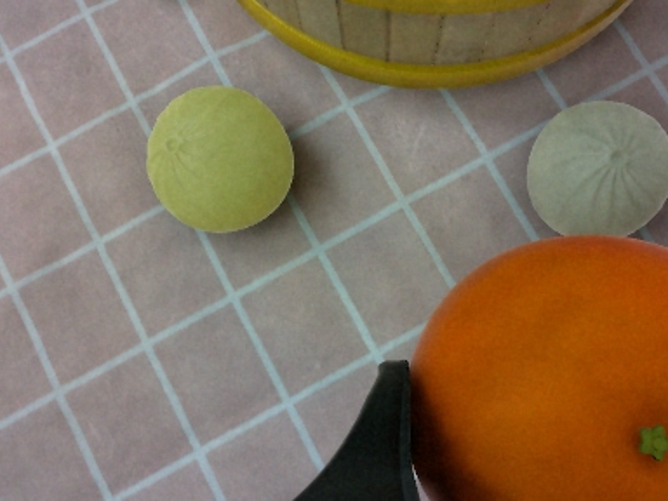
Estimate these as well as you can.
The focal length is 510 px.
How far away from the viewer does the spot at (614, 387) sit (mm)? ~79 mm
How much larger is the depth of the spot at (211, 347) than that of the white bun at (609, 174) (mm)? ~40 mm
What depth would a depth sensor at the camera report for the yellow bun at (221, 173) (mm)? ~178 mm
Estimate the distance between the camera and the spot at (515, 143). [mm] ~205 mm
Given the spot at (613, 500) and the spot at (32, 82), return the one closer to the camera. the spot at (613, 500)
